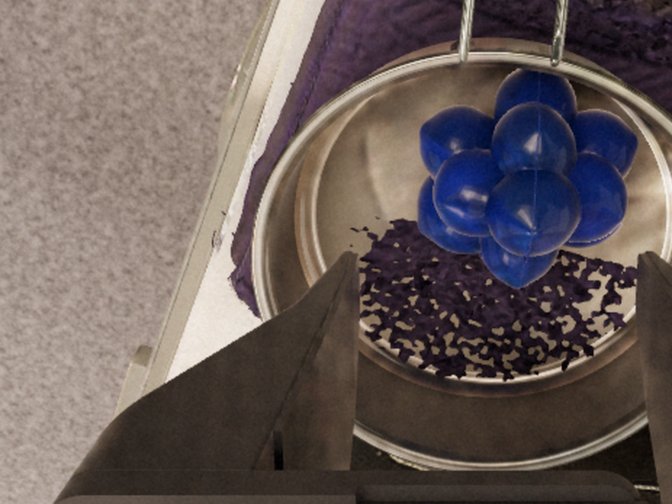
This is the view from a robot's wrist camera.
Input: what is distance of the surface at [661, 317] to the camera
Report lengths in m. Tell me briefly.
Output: Maybe 0.162 meters.
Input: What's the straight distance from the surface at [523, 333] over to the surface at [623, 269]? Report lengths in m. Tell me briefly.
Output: ~0.029 meters
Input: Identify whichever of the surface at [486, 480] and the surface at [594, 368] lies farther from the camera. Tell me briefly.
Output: the surface at [594, 368]
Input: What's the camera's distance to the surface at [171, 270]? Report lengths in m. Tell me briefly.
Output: Roughly 1.025 meters from the viewpoint.
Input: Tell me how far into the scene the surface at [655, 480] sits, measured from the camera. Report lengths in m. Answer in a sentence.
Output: The depth is 0.281 meters.
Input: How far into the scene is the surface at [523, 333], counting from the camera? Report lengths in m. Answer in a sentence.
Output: It's 0.248 meters away.
